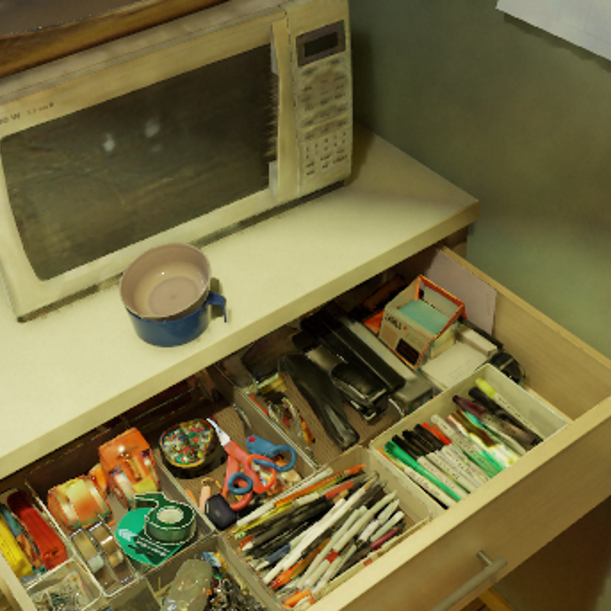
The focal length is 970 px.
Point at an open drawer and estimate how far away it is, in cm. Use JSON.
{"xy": [414, 569], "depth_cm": 106.0}
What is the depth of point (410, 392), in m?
1.35
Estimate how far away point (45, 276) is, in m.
1.21
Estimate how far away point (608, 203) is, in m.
1.21
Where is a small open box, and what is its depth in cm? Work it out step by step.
Pixel: (417, 330)
Edges: (395, 352), (448, 293)
Apparent size = √((448 − 395)² + (352 − 293)²) = 79 px
Real size ≈ 11.6 cm
Depth = focal length × real size ÷ apparent size = 970 × 11.6 ÷ 79 = 142.4 cm
